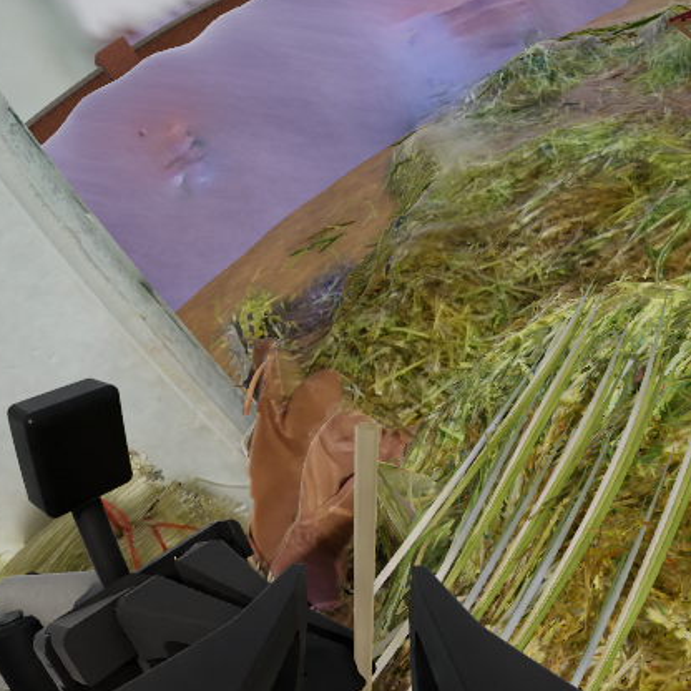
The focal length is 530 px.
Q1. Say the depth of the spot at pixel [686, 638].
A1. roughly 10.6 inches

Q2. Check whether the distance from the camera to the long white stalk located at [362, 560] is below 7.7 inches. (Y/N)
A2. Y

Q3. In three-dimensional space, how far apart are the long white stalk located at [362, 560] and the spot at pixel [347, 651]?
A3. roughly 1.3 inches

Q4. Tell me the distance between the camera and the spot at pixel [125, 613].
A4. roughly 5.6 inches

Q5. How far away does the spot at pixel [39, 500] sit from the point where this was shot?
A5. roughly 6.6 inches

Q6. What is the distance between the camera and the spot at pixel [676, 450]?
A6. roughly 14.0 inches

Q7. is the spot at pixel [661, 441] behind the spot at pixel [347, 651] depth-wise
(Y/N)
A7. Y

